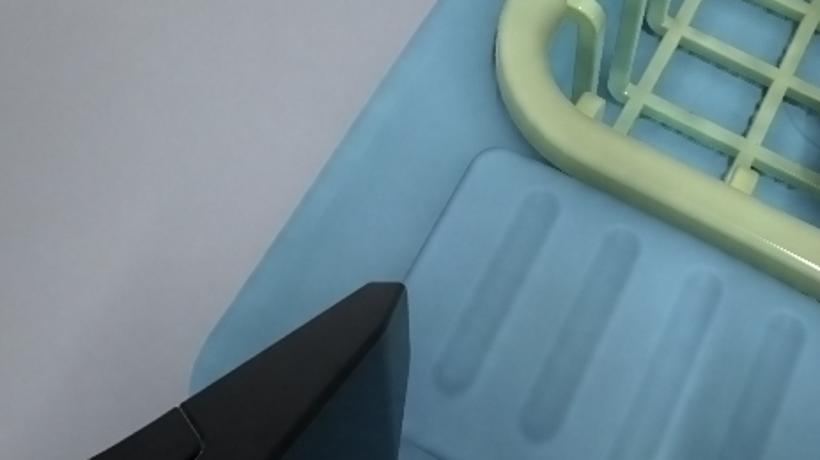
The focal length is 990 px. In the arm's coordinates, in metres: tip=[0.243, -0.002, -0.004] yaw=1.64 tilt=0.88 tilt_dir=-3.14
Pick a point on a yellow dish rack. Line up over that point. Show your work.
Yellow dish rack: at (567, 138)
Going straight down, the gripper lands at: (579, 437)
Error right in the picture ≈ -0.002 m
Error up in the picture ≈ 0.049 m
Picture right, in the arm's axes = (cos(yaw), sin(yaw)) = (cos(1.64), sin(1.64)) = (-0.069, 0.998)
Picture up, in the arm's axes = (-sin(yaw), cos(yaw)) = (-0.998, -0.069)
Move = error right × picture right + error up × picture up = -0.002 × (-0.069, 0.998) + 0.049 × (-0.998, -0.069) = (-0.049, -0.005) m
Target = tip + move = (0.243, -0.002) + (-0.049, -0.005) = (0.194, -0.007) m
Length of the move = √((-0.049)² + (-0.005)²) = 0.049 m
Lined up before moving (within 0.02 m)? 0.049 ≥ 0.02, so no
